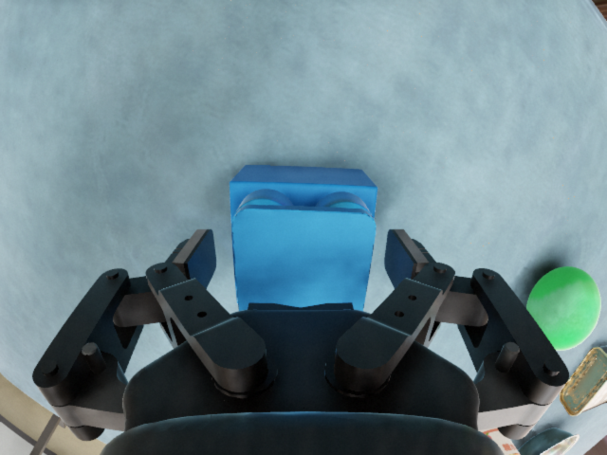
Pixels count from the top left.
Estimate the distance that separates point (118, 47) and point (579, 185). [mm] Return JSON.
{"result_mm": 319}

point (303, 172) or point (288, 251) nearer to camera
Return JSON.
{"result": "point (288, 251)"}

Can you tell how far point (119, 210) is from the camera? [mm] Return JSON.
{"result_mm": 170}

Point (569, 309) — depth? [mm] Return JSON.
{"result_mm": 146}

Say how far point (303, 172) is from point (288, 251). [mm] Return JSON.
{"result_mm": 49}

